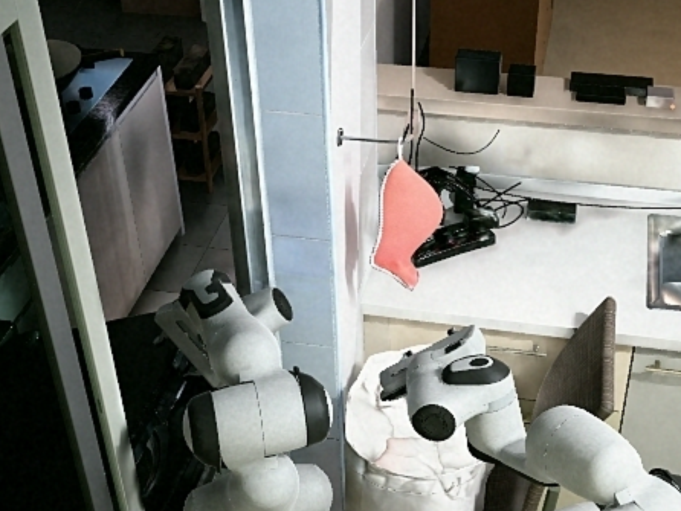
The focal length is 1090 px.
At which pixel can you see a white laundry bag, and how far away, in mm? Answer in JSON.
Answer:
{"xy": [371, 493], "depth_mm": 2498}

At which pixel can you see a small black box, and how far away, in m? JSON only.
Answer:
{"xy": [522, 75], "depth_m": 2.889}

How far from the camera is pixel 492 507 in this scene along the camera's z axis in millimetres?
2713

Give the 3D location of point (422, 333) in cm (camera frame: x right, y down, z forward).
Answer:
(20.3, 19.3, 271.5)

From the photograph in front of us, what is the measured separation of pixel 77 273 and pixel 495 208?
1731 millimetres

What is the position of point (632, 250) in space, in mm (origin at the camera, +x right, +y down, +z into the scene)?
(754, -12, 2812)

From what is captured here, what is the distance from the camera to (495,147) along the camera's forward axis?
3.021 m

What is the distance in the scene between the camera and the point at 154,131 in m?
3.986

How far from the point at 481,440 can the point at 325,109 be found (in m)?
0.715

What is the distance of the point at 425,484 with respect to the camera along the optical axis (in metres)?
2.445

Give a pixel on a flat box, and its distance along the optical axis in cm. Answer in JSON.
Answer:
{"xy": [584, 89], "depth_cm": 290.1}

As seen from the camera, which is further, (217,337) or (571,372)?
(571,372)

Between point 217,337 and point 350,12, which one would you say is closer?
point 217,337

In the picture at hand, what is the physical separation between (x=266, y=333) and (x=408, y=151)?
1512 millimetres

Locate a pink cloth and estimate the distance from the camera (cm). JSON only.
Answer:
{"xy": [414, 224], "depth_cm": 230.6}

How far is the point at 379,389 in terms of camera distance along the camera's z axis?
102.26 inches

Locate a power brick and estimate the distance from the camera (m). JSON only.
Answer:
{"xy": [558, 212], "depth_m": 2.903}

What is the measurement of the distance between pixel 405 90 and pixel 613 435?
5.418ft

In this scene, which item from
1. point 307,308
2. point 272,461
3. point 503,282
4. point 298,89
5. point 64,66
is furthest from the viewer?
point 64,66

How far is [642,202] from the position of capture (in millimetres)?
2993

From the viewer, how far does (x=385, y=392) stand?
1.926 metres

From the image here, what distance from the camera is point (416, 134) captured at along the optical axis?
274.3 cm
